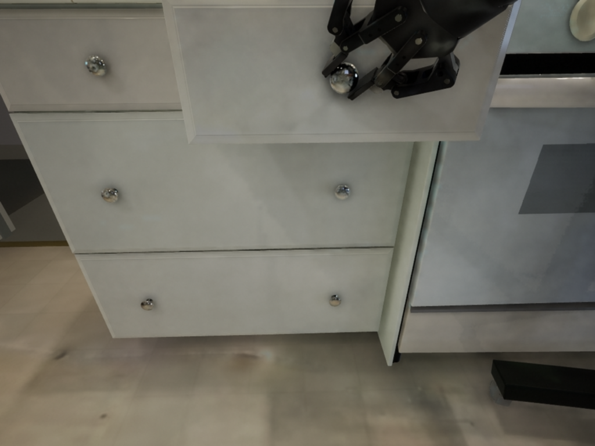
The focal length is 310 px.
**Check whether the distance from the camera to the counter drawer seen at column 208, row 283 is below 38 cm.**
No

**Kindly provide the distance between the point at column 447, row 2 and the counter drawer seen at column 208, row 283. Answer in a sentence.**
In the real scene, the point at column 447, row 2 and the counter drawer seen at column 208, row 283 are separated by 70.6 cm, point to point.

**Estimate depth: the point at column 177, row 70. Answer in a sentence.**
The point at column 177, row 70 appears at a camera distance of 34.1 cm.

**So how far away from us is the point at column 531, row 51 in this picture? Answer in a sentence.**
Looking through the camera, the point at column 531, row 51 is about 45.7 cm away.

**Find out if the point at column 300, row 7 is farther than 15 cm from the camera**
Yes

